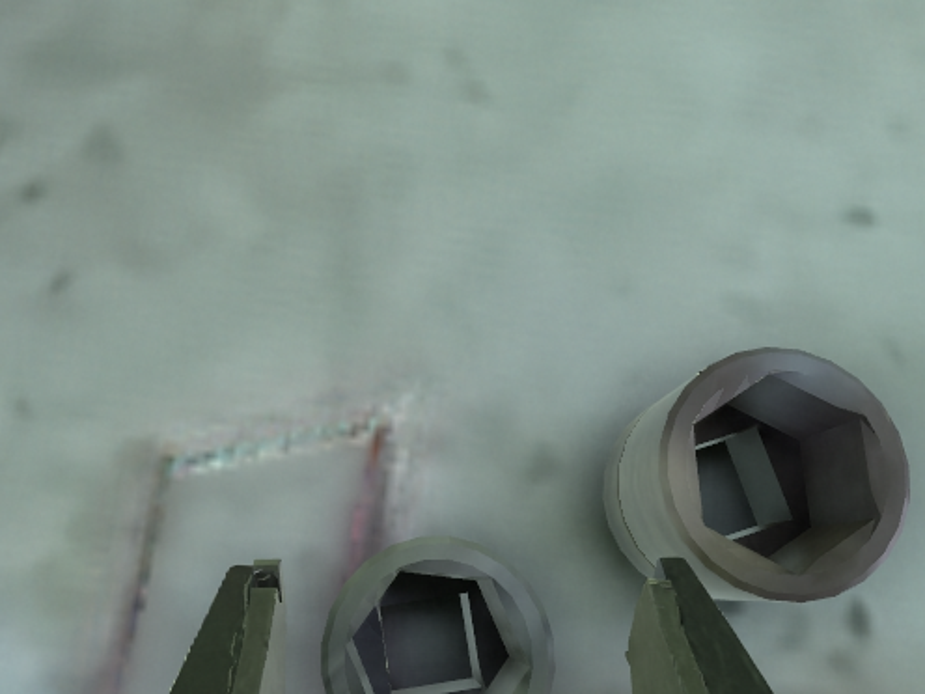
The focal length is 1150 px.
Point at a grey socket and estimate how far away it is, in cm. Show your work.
Position in the image: (478, 575)
Endpoints: (328, 614), (545, 614)
Apparent size = 545 - 328 = 217 px
Physical size ≈ 2.4 cm
Depth = focal length * physical size / apparent size = 1150 * 2.4 / 217 = 12.7 cm
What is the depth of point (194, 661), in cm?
10.4
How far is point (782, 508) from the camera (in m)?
0.154
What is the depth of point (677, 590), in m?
0.112
